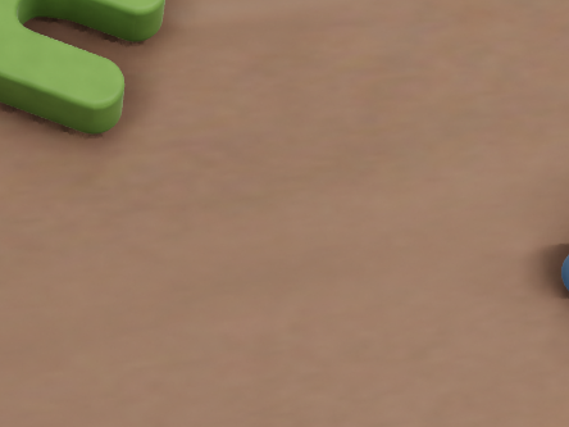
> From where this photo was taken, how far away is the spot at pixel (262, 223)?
about 22.5 cm
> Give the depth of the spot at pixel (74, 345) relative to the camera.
about 21.4 cm
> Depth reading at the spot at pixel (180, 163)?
about 22.7 cm
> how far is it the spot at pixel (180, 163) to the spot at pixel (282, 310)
about 2.5 cm
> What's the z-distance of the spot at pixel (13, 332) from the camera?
about 21.3 cm
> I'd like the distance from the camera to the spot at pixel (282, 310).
about 22.0 cm
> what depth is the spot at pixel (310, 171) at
about 22.9 cm
